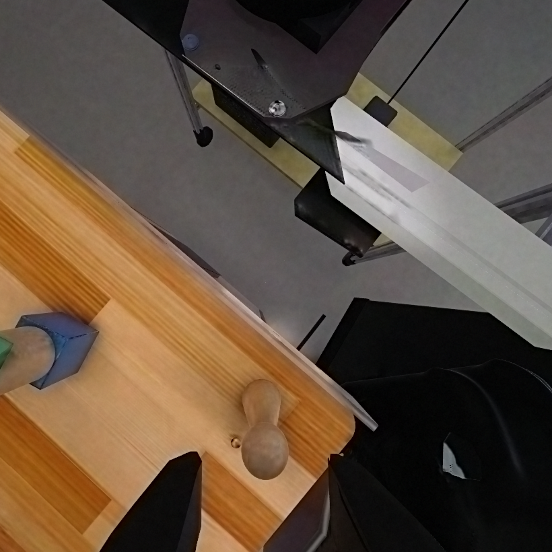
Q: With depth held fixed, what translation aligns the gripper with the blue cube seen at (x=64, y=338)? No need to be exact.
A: 0.10 m left, then 0.05 m up
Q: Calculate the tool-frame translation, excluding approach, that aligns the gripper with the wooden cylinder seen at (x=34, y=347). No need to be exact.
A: 0.11 m left, then 0.04 m up
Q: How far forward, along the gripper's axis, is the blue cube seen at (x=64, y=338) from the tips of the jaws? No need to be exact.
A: 0.04 m
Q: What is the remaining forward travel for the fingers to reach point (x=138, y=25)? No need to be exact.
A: 0.04 m
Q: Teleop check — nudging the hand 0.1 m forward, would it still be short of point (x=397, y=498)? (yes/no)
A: Yes
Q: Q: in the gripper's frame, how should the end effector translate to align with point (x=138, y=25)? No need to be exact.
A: 0.07 m left, then 0.23 m up
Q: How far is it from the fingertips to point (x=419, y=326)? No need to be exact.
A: 0.40 m
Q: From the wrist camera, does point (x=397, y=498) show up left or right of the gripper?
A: Right
